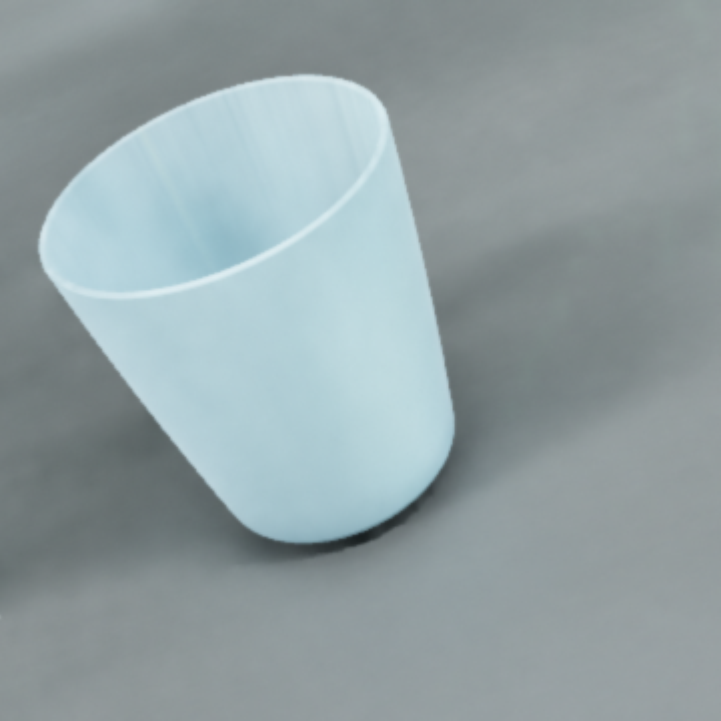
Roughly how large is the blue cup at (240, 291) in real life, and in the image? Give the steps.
Physical size ≈ 10.1 cm
Edges: (192, 100), (303, 542)
Apparent size = √((303 − 192)² + (542 − 100)²) = 456 px
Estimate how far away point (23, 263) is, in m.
0.456
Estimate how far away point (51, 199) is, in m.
0.485
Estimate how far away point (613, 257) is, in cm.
35.0
